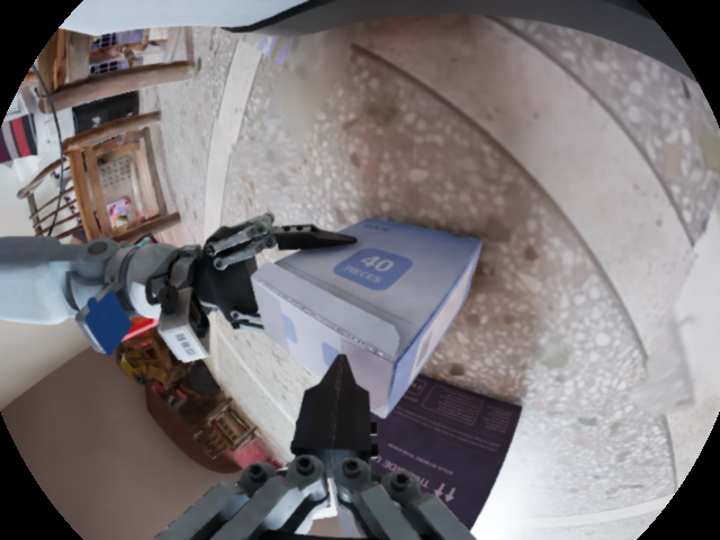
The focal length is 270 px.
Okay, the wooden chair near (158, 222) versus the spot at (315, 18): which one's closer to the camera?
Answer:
The spot at (315, 18)
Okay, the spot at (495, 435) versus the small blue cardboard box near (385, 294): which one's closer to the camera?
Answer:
The small blue cardboard box near (385, 294)
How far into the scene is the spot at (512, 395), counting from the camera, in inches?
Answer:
9.4 in
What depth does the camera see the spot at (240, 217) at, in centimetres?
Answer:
42.8 cm
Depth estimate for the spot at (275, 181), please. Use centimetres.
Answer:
32.9 cm
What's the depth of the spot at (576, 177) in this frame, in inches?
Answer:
5.3 in
